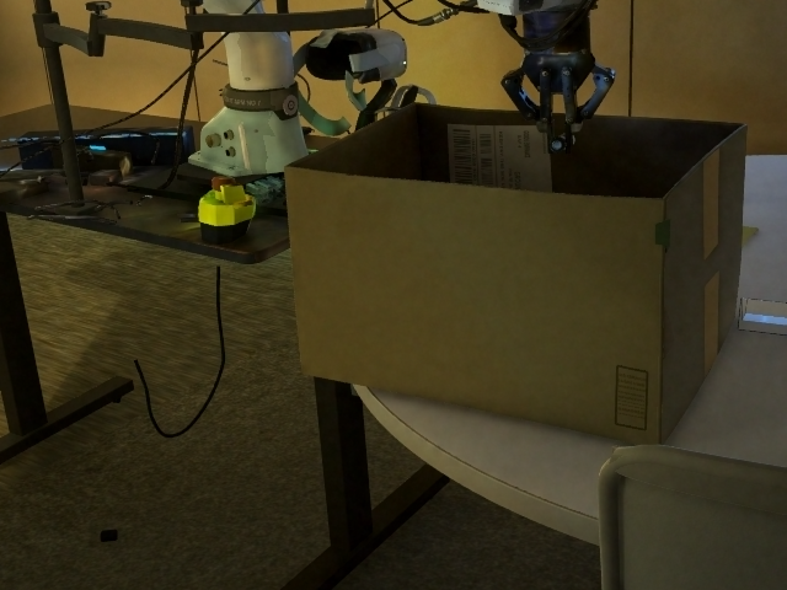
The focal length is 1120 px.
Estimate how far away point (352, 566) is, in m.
2.139
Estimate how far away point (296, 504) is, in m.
2.426
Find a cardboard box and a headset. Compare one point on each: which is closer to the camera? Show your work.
Cardboard box: at (642, 235), depth ~ 110.5 cm
Headset: at (359, 51), depth ~ 207.9 cm
Compare the depths: 110.5 < 207.9
Closer to the camera: cardboard box
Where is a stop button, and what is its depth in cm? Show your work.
Position in the image: (218, 226)
Edge pixels: (213, 243), (236, 183)
Apparent size = sqrt((236 - 213)**2 + (243 - 183)**2) = 64 px
Actual size ~ 9.7 cm
Depth = focal length * actual size / apparent size = 1120 * 9.7 / 64 = 169.8 cm
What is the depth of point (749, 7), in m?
2.934
